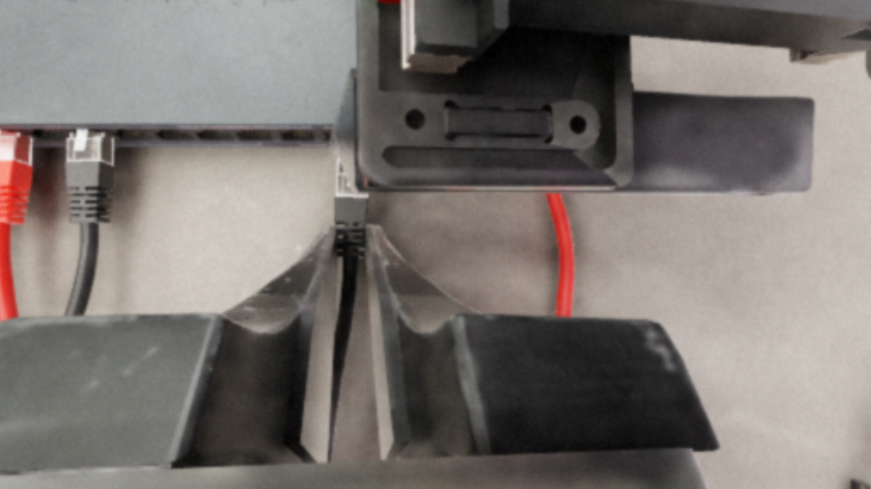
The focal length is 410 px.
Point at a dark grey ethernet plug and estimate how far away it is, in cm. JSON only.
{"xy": [84, 150], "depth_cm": 14.2}
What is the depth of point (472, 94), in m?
0.071
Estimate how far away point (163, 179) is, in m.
0.163
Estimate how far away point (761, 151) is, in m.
0.087
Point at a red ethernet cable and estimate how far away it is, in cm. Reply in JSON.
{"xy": [9, 303], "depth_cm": 13.8}
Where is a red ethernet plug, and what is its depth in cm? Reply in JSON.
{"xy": [5, 180], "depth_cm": 14.0}
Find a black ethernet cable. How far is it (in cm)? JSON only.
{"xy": [89, 238], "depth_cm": 14.3}
